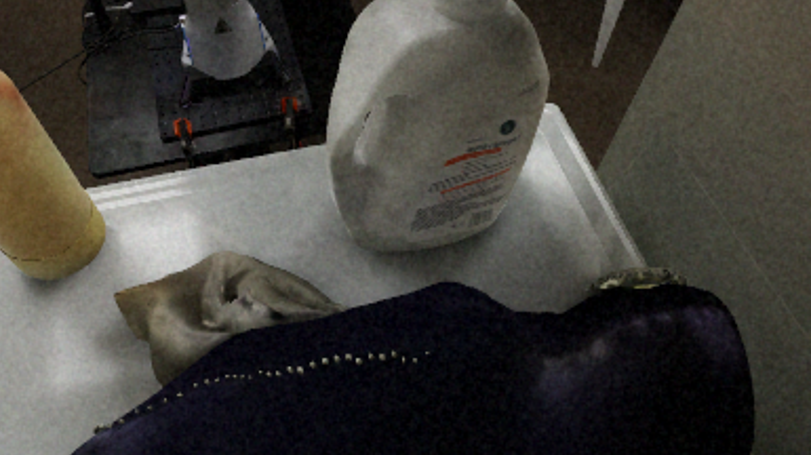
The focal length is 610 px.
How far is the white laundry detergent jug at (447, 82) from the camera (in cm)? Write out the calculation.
True size ≈ 16.2 cm
Edges: (330, 103), (547, 66)
Size in the image = sqrt((547 - 330)^2 + (103 - 66)^2) = 220 px
Distance from the camera = focal length * true size / size in the image = 610 * 16.2 / 220 = 44.9 cm
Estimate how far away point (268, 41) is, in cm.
123.1
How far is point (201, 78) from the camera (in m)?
1.19
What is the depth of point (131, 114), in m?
1.23
